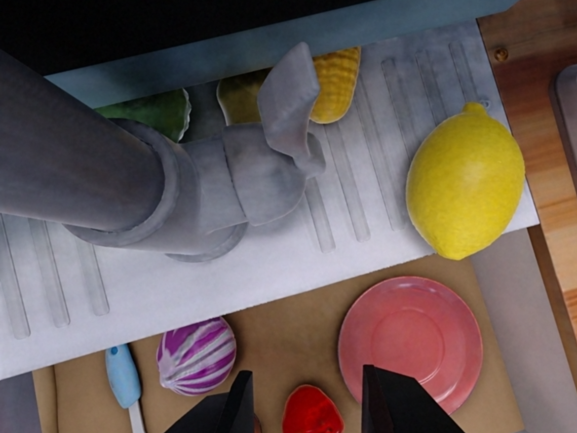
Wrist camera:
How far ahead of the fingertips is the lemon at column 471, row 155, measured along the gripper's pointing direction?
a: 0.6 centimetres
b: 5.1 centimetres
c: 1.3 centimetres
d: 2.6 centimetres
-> b: 5.1 centimetres
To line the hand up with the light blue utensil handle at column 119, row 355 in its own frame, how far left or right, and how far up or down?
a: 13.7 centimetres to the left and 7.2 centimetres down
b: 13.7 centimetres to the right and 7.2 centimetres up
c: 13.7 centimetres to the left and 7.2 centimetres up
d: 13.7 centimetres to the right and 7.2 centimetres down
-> a: 13.7 centimetres to the left and 7.2 centimetres down
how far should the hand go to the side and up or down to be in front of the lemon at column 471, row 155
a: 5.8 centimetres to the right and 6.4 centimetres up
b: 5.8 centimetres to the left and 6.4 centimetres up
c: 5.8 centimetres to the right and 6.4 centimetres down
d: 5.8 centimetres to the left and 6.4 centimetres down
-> a: 5.8 centimetres to the right and 6.4 centimetres up
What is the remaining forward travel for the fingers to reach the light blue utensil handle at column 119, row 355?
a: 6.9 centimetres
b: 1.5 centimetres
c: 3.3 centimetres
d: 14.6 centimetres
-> d: 14.6 centimetres
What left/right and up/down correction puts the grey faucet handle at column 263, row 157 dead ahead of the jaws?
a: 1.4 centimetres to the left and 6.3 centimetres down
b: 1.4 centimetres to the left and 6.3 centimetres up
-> b: 1.4 centimetres to the left and 6.3 centimetres up
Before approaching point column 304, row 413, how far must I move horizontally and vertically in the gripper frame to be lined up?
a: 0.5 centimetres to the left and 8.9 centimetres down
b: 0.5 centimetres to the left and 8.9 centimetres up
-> a: 0.5 centimetres to the left and 8.9 centimetres down
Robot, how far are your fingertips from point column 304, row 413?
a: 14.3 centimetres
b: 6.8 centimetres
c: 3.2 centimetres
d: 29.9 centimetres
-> a: 14.3 centimetres
